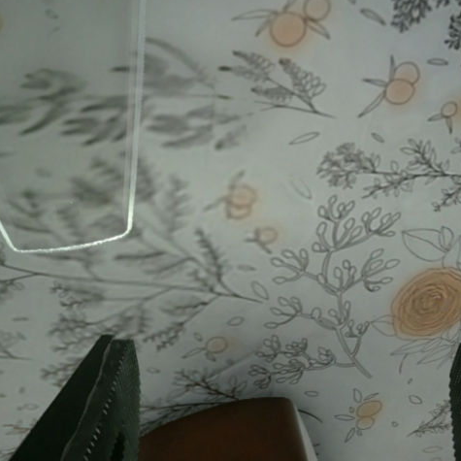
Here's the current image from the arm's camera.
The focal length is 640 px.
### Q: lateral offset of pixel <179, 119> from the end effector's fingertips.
0.033 m to the left

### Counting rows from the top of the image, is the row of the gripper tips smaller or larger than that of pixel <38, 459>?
Smaller

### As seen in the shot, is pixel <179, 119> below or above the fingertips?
Above

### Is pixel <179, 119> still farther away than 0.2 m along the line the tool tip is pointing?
No

